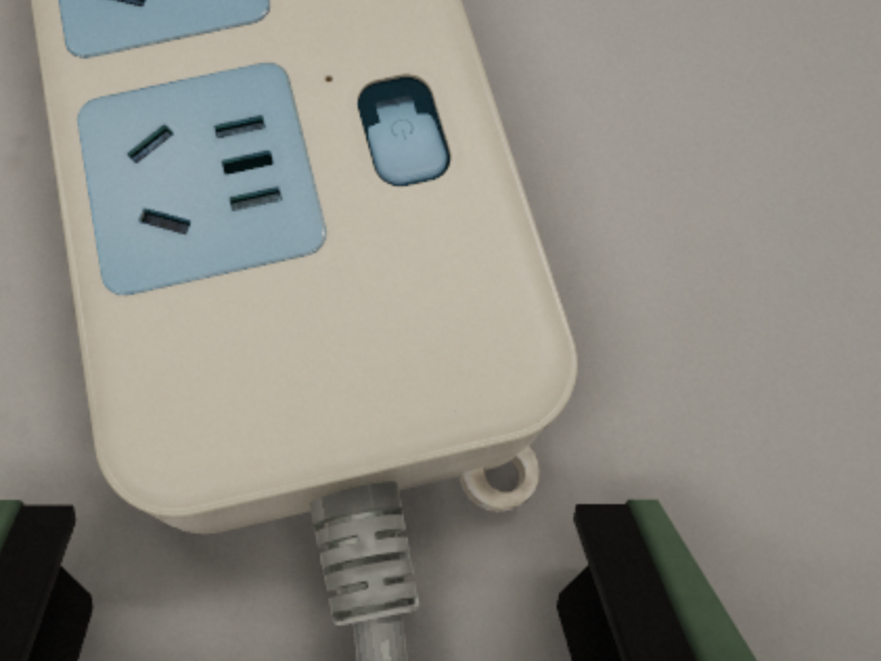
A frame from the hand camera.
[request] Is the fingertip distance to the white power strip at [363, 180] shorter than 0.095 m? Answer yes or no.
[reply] Yes.
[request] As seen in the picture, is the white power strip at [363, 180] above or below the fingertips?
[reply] Above.
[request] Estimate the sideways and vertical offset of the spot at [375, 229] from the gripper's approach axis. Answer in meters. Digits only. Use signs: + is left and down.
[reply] -0.008, -0.043
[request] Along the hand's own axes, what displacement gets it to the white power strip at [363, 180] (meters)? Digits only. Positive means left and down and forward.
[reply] -0.006, -0.048, 0.019
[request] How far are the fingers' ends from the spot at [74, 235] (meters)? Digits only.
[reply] 0.058
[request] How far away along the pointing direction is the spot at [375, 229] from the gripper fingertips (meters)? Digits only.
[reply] 0.013
